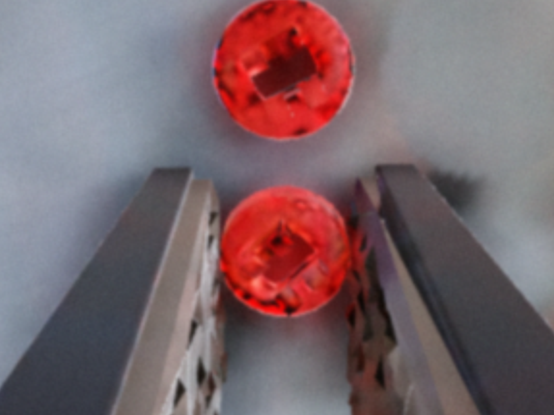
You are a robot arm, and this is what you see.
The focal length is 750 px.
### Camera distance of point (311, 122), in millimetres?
about 71 millimetres

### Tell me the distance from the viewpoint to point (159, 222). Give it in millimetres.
about 62 millimetres

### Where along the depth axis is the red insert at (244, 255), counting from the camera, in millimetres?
about 73 millimetres

